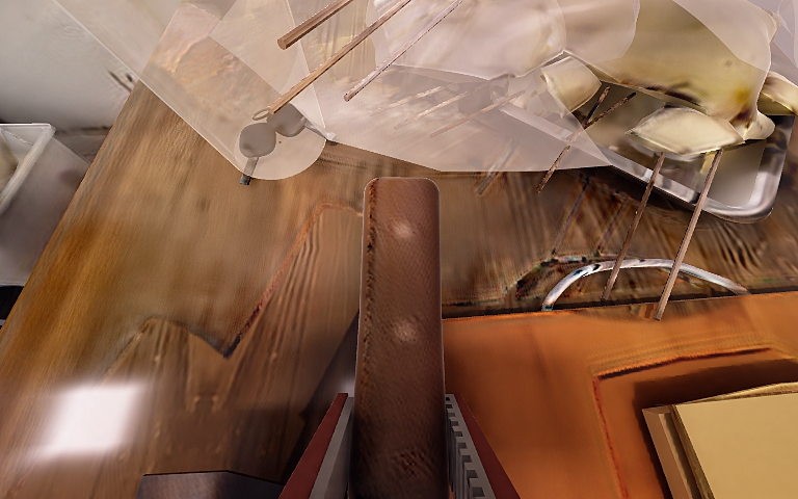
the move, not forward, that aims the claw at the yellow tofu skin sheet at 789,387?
The offset is 6.1 inches to the right and 0.3 inches up.
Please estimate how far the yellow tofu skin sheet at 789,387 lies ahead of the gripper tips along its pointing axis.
0.4 inches more.
